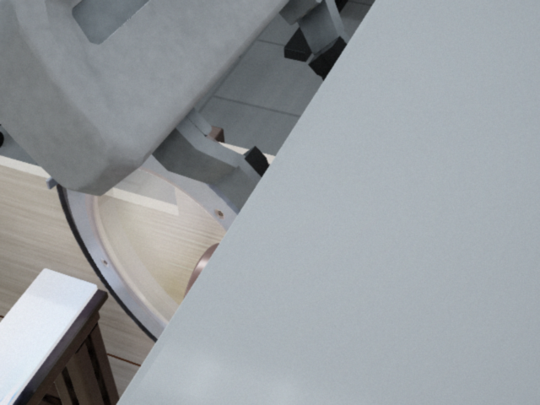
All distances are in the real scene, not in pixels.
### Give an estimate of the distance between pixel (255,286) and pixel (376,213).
Approx. 46 mm

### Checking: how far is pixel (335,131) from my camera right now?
Approx. 302 mm

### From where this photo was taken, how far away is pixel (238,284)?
Approx. 255 mm

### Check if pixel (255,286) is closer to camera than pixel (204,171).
Yes

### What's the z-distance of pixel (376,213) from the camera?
Approx. 273 mm

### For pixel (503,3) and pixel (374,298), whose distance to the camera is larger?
Pixel (503,3)

